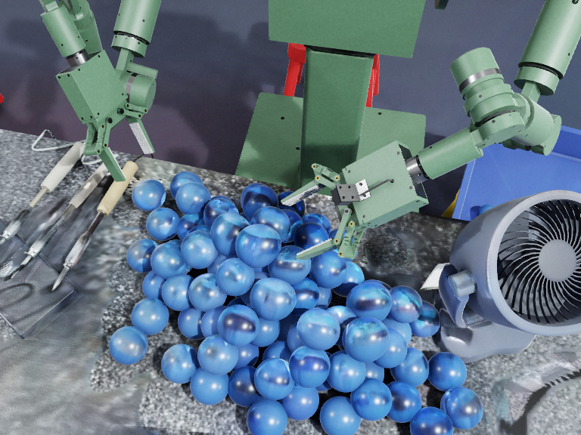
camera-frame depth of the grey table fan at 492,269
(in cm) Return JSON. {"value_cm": 84.3}
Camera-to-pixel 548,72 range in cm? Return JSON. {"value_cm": 103.3}
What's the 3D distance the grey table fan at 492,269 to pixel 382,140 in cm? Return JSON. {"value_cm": 107.6}
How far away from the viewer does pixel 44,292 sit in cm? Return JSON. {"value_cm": 106.6}
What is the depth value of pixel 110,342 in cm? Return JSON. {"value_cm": 98.6}
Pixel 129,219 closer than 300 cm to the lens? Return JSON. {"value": true}
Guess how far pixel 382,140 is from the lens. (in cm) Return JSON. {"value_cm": 187.4}
